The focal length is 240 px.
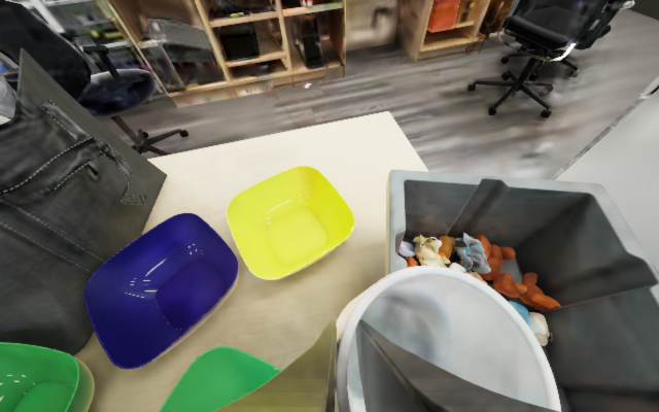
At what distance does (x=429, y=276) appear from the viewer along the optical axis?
0.102 m

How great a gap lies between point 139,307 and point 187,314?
0.079 m

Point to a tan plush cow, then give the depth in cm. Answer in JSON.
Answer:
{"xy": [423, 246], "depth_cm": 36.4}

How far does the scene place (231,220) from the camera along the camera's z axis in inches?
16.52

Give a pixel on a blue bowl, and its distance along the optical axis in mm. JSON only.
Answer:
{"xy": [180, 278], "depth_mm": 438}

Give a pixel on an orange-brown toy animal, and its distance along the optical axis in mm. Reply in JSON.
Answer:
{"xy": [503, 286], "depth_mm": 353}

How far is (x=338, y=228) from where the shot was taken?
45.0cm

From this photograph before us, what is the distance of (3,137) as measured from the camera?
251 millimetres

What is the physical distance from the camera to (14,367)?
344 mm

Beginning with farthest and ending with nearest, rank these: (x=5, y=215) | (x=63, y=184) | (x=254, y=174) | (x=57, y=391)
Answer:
(x=254, y=174), (x=57, y=391), (x=63, y=184), (x=5, y=215)

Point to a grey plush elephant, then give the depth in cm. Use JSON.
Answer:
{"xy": [471, 245], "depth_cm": 36.9}

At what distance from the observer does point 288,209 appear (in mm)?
504

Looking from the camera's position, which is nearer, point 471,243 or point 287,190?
point 471,243

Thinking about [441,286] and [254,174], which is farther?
[254,174]

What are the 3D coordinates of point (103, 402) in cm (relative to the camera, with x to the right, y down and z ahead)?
(-32.9, 28.6, 34.3)

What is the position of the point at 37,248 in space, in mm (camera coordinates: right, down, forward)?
(-372, 54, 300)

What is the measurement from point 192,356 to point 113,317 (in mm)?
130

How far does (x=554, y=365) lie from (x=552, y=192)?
9.34 inches

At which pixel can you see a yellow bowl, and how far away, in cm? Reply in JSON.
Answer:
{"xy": [262, 228], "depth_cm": 48.1}

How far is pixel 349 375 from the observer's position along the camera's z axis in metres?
0.150

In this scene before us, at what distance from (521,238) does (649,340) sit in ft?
0.608

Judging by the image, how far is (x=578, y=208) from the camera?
31.6cm
